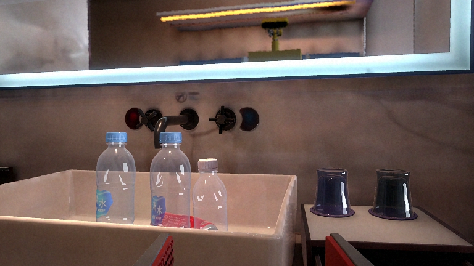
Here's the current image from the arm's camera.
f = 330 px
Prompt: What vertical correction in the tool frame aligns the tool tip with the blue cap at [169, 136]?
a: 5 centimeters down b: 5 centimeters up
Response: b

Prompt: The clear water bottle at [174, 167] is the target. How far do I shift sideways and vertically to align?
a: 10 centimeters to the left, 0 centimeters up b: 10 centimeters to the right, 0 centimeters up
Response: a

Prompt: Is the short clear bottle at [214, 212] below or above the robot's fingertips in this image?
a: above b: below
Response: a

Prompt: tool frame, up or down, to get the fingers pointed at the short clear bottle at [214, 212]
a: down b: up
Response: a

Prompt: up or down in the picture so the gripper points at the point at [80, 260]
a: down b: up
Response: a

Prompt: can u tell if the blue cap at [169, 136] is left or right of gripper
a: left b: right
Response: a

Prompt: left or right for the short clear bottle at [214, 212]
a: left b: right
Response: a

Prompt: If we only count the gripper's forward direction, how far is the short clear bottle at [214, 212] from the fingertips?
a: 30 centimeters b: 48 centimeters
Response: a

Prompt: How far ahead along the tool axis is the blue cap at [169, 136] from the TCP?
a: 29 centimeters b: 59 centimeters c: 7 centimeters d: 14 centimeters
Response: a

